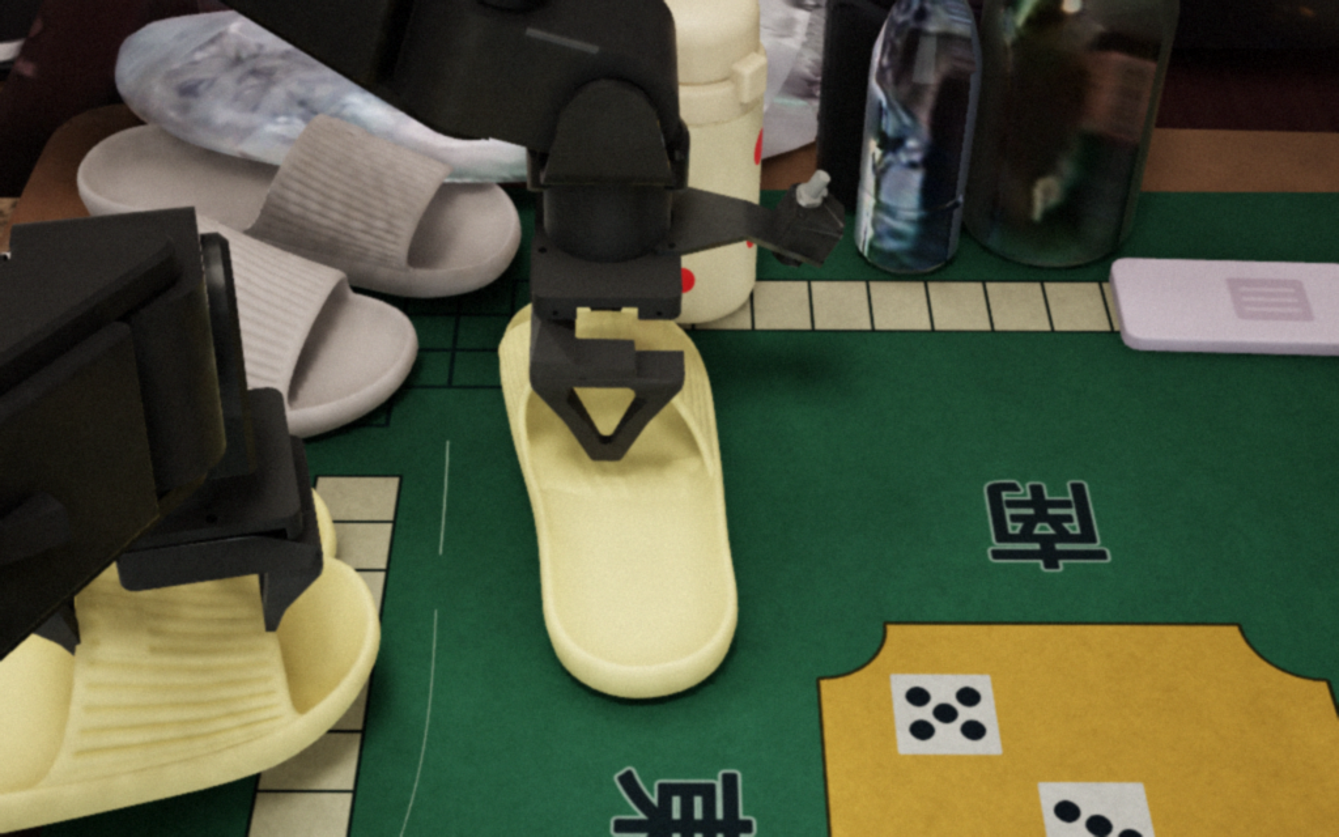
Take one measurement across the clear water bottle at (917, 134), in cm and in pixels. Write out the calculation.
Real span ~ 5.7 cm
Edge pixels: (864, 130), (972, 140)
Apparent span = sqrt((972 - 864)**2 + (140 - 130)**2) = 108 px
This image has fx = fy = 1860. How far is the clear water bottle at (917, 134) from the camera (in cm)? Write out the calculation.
Depth = focal length * real span / apparent span = 1860 * 5.7 / 108 = 98.2 cm
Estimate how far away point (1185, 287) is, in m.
1.002
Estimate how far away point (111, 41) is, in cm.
121.2
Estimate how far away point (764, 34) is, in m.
1.005
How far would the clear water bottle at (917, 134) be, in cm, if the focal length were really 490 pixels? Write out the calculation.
Depth = focal length * real span / apparent span = 490 * 5.7 / 108 = 25.9 cm
